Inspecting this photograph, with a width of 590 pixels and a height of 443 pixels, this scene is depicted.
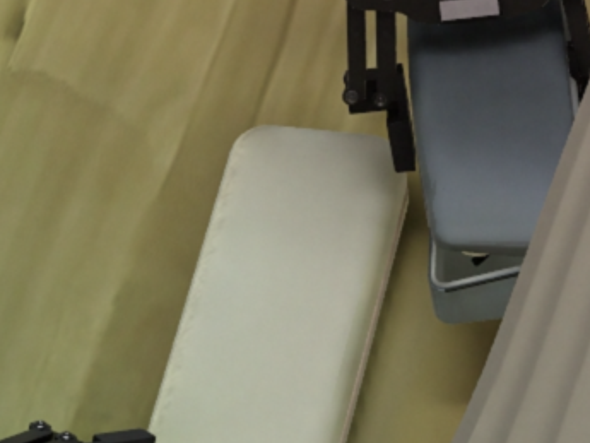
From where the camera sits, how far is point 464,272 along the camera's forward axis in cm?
139.4

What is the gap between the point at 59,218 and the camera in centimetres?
150.9

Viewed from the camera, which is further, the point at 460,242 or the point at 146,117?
the point at 146,117

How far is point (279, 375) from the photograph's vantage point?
1.410m

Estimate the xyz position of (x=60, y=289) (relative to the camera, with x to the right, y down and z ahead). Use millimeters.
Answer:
(-87, 25, 1488)

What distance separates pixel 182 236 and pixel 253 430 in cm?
12.3

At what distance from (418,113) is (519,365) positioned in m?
0.892

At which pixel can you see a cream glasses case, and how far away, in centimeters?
(257,272), 143.9 centimeters

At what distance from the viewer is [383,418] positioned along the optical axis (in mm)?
1433

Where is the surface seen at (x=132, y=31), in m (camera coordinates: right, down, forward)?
(-0.063, -0.074, 1.562)

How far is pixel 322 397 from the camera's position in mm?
1403

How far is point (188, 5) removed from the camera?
5.141ft

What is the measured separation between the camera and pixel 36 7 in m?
1.576

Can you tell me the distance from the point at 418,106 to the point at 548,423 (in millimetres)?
875

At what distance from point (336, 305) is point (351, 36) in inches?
3.96

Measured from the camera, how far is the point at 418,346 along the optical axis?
145.1 centimetres

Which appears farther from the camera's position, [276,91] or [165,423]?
[276,91]
